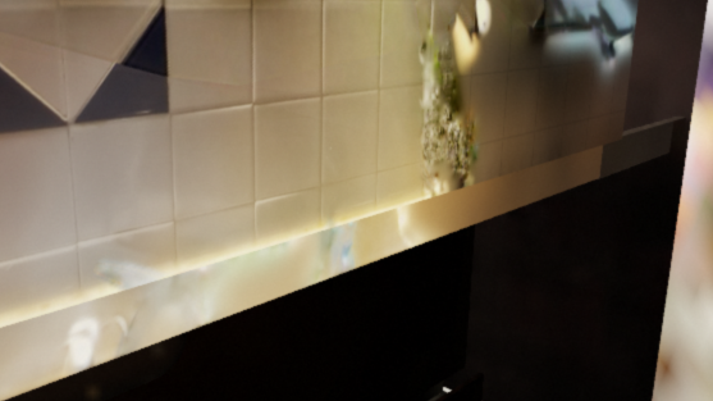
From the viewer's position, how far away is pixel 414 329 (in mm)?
2271

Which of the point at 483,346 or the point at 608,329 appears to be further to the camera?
the point at 483,346

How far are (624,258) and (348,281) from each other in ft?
2.507

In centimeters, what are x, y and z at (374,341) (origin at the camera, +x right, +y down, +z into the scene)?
(4.9, 38.3, 212.7)

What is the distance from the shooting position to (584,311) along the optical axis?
2.245 meters

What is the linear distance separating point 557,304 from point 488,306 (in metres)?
0.238

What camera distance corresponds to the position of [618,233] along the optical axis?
2.138m

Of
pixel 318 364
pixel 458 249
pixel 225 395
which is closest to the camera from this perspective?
pixel 225 395

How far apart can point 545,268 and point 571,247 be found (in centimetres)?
10.7

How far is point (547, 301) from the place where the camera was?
91.21 inches

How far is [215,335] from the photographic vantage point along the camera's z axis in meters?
1.665

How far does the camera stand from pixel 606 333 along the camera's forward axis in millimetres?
2214

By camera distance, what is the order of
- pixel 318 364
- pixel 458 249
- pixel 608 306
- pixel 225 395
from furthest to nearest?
pixel 458 249, pixel 608 306, pixel 318 364, pixel 225 395

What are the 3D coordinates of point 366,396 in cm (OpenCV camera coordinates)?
(2.8, 53.8, 214.7)

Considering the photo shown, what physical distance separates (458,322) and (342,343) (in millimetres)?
574

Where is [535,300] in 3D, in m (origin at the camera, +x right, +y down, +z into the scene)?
(0.534, 0.298, 2.341)

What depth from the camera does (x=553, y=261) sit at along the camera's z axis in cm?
228.0

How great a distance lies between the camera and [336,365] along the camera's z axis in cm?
201.3

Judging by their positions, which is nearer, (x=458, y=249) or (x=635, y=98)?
(x=635, y=98)

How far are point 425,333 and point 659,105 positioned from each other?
90.9 cm

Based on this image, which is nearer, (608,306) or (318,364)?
(318,364)

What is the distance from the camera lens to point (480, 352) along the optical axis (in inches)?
98.61

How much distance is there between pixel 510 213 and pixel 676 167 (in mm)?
506
